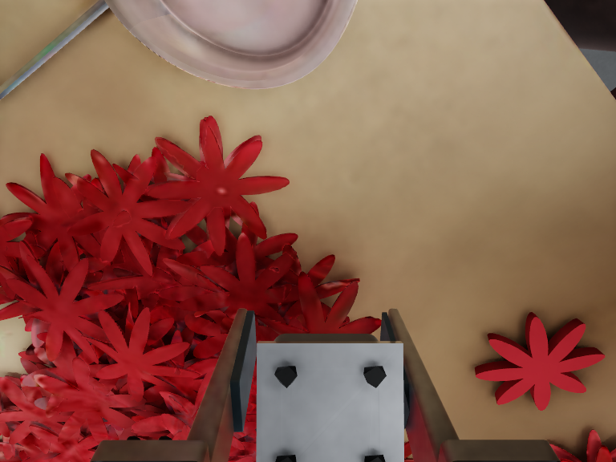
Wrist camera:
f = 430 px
measured depth of the red cutout at (314, 314): 18 centimeters.
farther target (the spot at pixel (367, 147), the spot at pixel (126, 8)): The spot at pixel (367, 147).
depth to the spot at pixel (541, 296): 22 centimeters.
depth at the spot at pixel (370, 368): 8 centimeters.
depth reading for the spot at pixel (2, 147): 21 centimeters.
depth at the spot at pixel (557, 280): 22 centimeters.
